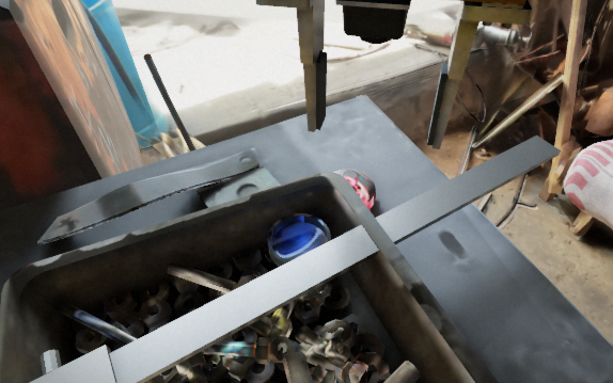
| the surface at 436,198 distance from viewpoint | 26.1 cm |
| the surface at 371,235 distance from viewpoint | 24.3 cm |
| the surface at 375,302 distance from viewpoint | 25.2 cm |
| the surface at 601,104 distance from viewpoint | 144.6 cm |
| the surface at 331,354 distance from viewpoint | 22.0 cm |
